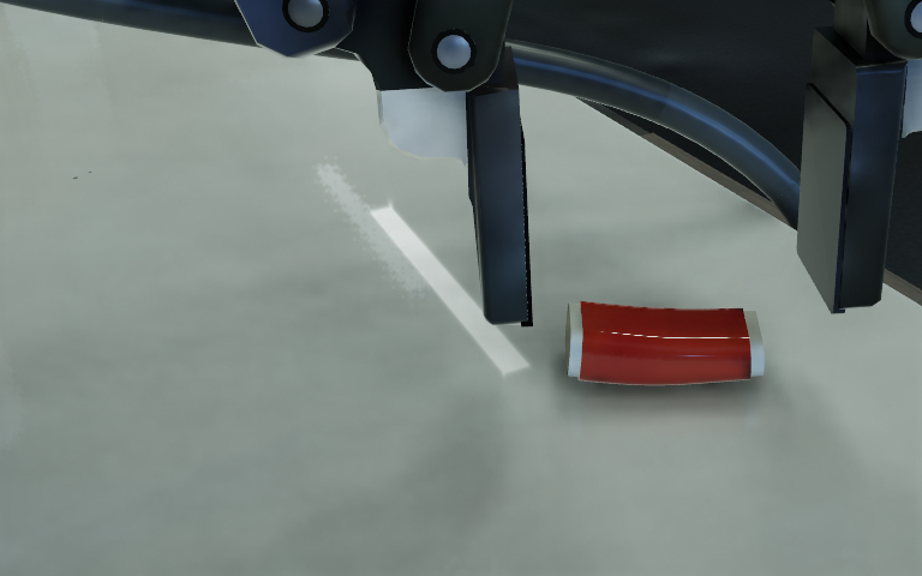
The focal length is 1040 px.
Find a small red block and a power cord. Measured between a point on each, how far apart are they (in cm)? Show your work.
Small red block: at (615, 341), depth ~ 16.3 cm
Power cord: at (597, 88), depth ~ 20.7 cm
Difference in the image plane ~ 4.8 cm
Depth difference = 20.7 - 16.3 = 4.4 cm
Straight-line distance = sqrt(difference in the image plane**2 + depth difference**2) = sqrt(4.8**2 + 4.4**2) = 6.5 cm
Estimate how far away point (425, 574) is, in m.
0.136
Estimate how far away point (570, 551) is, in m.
0.137
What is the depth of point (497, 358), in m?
0.179
